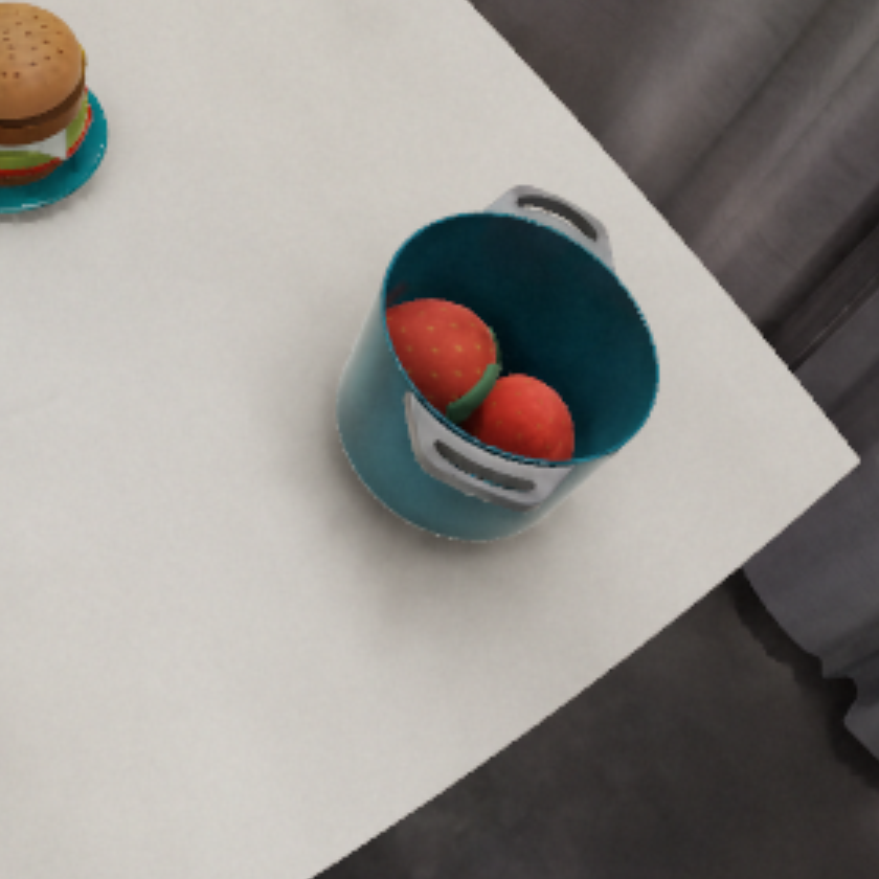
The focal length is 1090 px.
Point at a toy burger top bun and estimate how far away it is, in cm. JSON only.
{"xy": [10, 54], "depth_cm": 43.2}
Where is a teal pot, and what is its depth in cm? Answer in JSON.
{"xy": [601, 368], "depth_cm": 45.1}
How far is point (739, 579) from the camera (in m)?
1.390
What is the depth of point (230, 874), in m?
0.337
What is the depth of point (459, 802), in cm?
111.8
